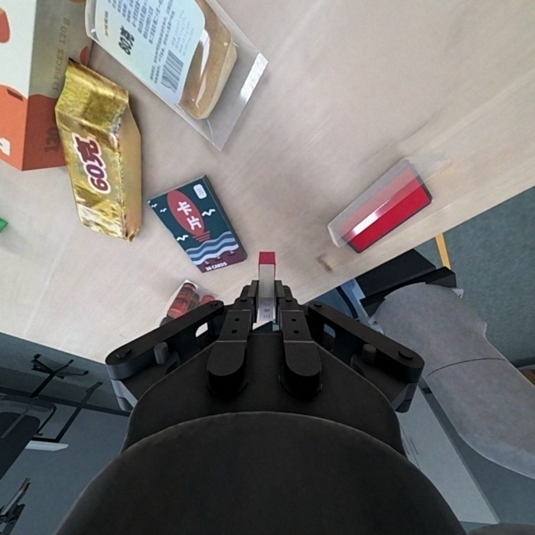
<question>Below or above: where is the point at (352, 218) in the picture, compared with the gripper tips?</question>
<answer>above</answer>
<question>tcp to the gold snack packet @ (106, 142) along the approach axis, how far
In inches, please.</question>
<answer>2.9 in</answer>
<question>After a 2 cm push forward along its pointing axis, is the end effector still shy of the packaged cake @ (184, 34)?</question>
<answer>yes</answer>
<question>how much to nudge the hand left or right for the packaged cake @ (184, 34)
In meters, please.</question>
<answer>left: 0.065 m</answer>
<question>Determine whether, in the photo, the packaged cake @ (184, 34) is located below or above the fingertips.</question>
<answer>above</answer>
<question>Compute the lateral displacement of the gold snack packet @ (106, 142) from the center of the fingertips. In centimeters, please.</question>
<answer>left: 17.2 cm</answer>
